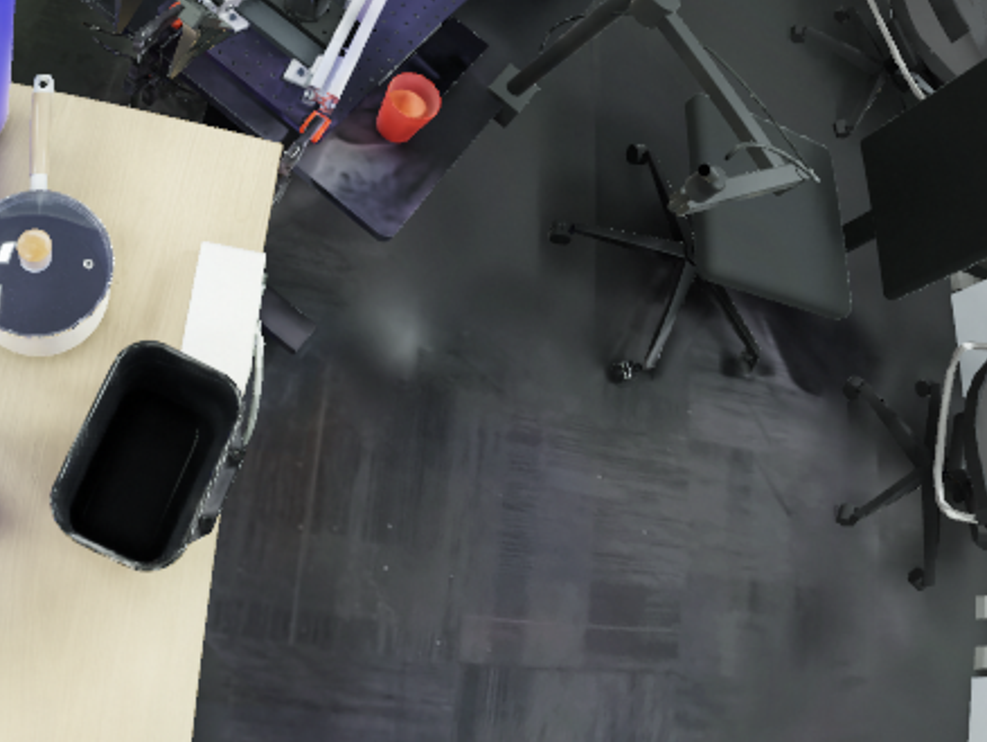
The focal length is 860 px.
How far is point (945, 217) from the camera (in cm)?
155.7
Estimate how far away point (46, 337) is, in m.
0.836
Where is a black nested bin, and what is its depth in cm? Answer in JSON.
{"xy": [122, 461], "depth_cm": 86.1}
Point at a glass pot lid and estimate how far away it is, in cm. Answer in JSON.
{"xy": [21, 287], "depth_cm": 83.1}
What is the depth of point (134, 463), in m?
0.865
